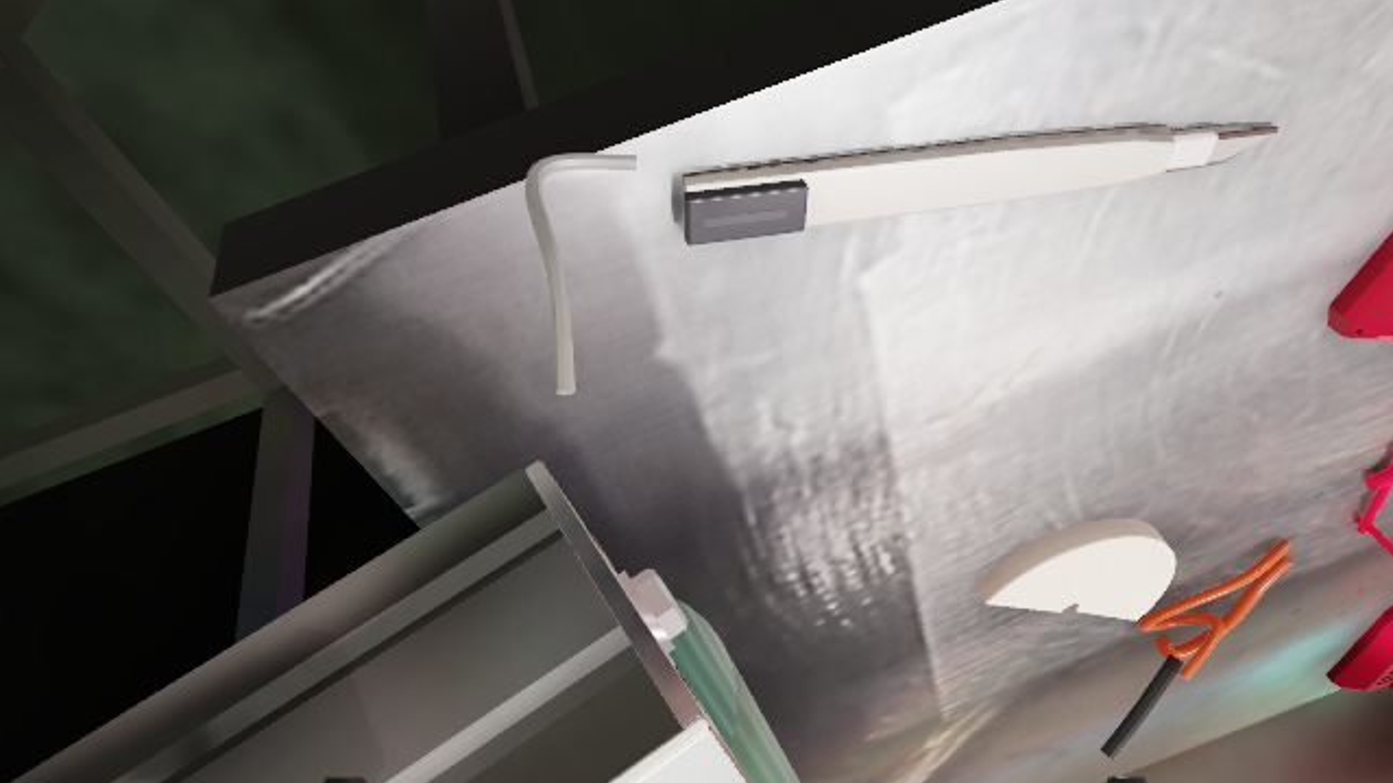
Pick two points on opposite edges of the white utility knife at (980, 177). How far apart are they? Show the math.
Real size ~ 1.6 cm
Edge pixels: (976, 139), (984, 204)
Size in the image = sqrt((984 - 976)**2 + (204 - 139)**2) = 65 px
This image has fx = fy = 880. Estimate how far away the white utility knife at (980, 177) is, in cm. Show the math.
Depth = focal length * real size / size in the image = 880 * 1.6 / 65 = 21.7 cm
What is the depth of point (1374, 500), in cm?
40.3
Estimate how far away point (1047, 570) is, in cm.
35.1
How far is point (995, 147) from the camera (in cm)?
20.8
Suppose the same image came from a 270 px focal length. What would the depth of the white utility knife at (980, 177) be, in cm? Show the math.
Depth = focal length * real size / size in the image = 270 * 1.6 / 65 = 6.6 cm
